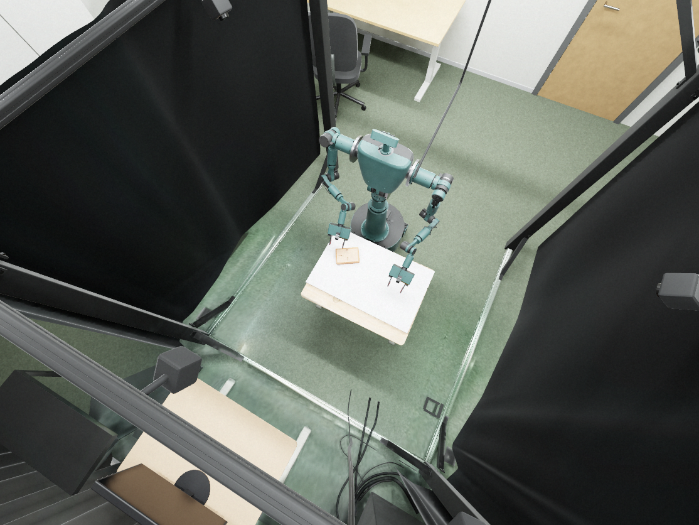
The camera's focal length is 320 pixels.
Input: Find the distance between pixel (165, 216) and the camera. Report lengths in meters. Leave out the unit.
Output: 1.85
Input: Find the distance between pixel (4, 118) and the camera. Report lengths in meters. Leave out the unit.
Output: 0.95
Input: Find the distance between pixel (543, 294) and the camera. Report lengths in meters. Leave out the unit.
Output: 2.26
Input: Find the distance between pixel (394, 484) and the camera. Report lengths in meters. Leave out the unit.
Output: 2.36
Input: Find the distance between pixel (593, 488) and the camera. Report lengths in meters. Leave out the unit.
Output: 1.00
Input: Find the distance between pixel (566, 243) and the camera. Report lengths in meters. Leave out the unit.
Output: 2.22
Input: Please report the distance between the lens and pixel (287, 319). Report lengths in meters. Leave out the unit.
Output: 2.81
